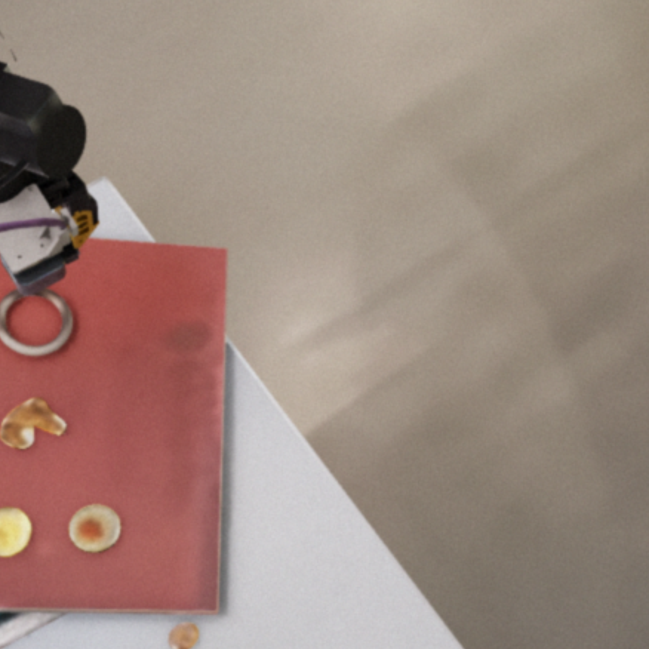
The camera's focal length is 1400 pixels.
Find the depth of the large red book at pixel x=145, y=424. Give it in feet.
Answer:
4.4 ft
How far does pixel x=120, y=477 sit from the brown ring at pixel x=12, y=298? Give it in feet.
Answer:
0.7 ft
What's the distance from my viewpoint to pixel x=147, y=476? Give it in feet.
Answer:
4.3 ft
Distance from the yellow disc at pixel x=0, y=534 to the large red book at pixel x=145, y=424? Give it in feet.
Answer:
0.5 ft
